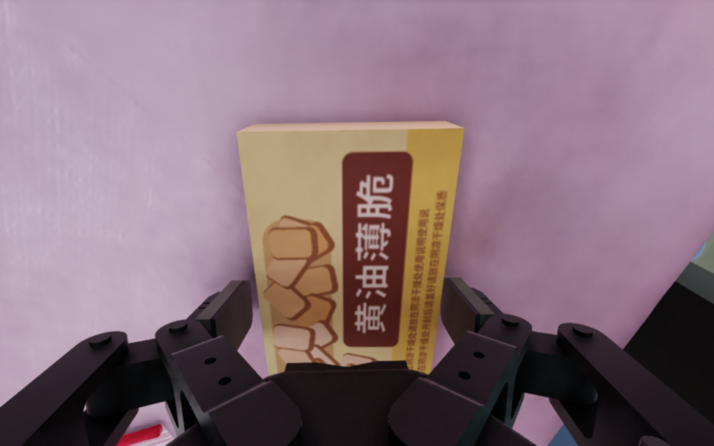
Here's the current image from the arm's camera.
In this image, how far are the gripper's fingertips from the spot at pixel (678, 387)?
28.0 cm
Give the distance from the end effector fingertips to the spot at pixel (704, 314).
28.1 cm
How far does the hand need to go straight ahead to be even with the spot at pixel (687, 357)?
6.8 cm
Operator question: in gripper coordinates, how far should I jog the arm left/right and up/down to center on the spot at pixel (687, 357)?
25.6 cm right / 8.6 cm down
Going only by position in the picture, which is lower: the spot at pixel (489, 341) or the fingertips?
the spot at pixel (489, 341)
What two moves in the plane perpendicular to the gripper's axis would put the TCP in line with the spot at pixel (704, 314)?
26.6 cm right / 5.3 cm down
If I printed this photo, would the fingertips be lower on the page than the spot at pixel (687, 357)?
no
